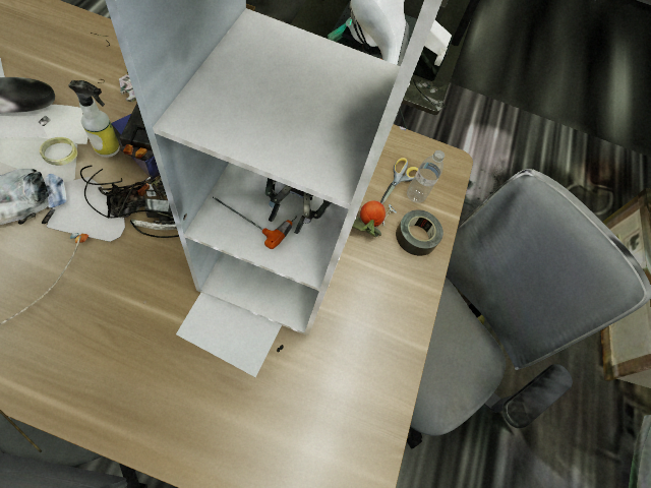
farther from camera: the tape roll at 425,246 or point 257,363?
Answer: The tape roll at 425,246.
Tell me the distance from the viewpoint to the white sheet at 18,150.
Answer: Approximately 123.6 cm.
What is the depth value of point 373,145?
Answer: Approximately 46.8 cm.
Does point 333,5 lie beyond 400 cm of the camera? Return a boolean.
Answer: False
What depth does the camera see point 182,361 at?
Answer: Approximately 103.7 cm.
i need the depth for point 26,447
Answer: Approximately 110.3 cm.
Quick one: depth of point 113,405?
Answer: Approximately 97.2 cm.
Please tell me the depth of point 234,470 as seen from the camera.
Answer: Approximately 94.7 cm.
